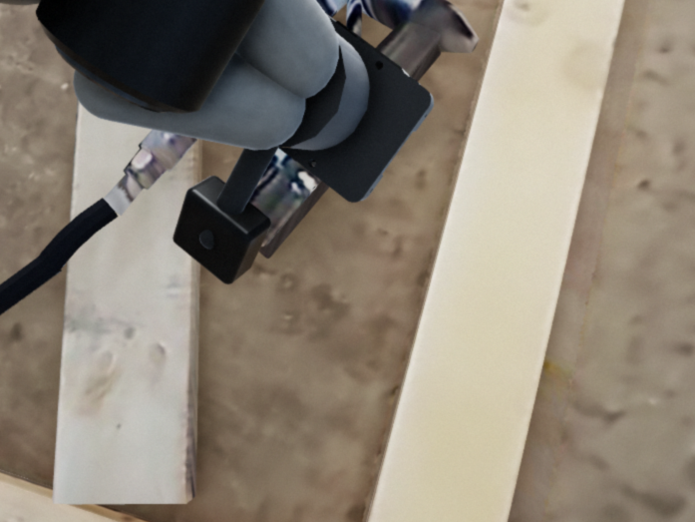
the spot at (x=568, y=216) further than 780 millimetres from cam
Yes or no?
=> No.
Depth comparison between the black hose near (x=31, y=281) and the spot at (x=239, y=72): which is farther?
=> The black hose near (x=31, y=281).
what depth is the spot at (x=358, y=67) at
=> 257 millimetres.
